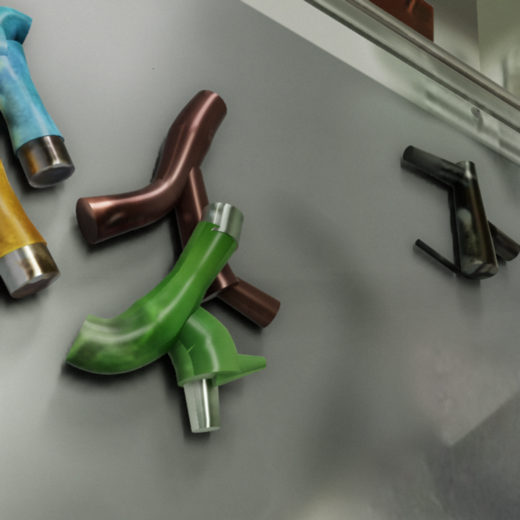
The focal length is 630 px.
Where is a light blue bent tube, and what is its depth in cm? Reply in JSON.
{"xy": [22, 109], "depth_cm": 30.8}
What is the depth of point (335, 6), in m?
0.519
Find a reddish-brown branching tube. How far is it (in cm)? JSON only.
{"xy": [93, 219], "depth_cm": 30.7}
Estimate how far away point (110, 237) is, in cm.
32.0
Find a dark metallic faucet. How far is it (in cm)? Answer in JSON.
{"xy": [472, 212], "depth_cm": 46.4}
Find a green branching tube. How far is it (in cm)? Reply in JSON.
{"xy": [172, 299], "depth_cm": 29.6}
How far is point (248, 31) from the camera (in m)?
0.448
